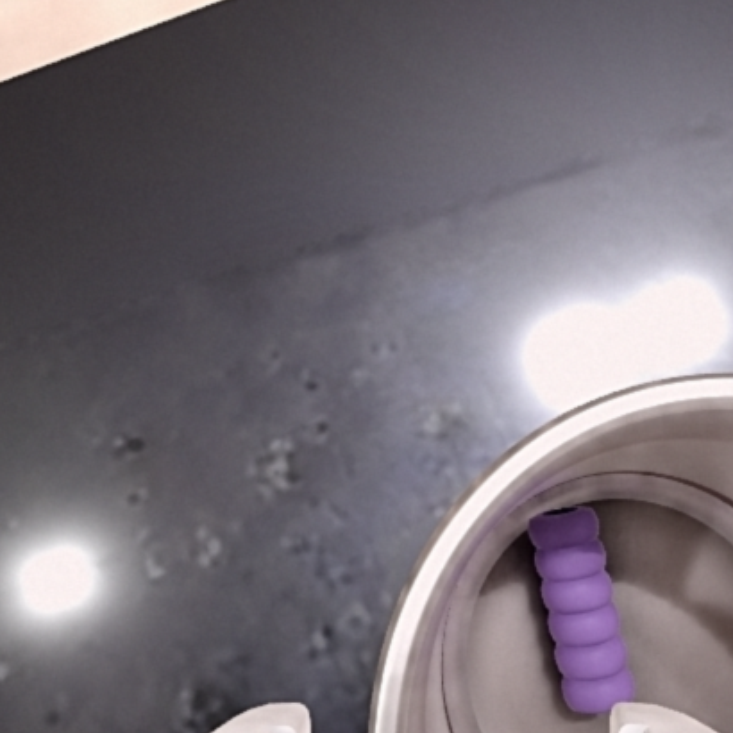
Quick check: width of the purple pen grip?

0.013 metres

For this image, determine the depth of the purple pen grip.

0.156 metres

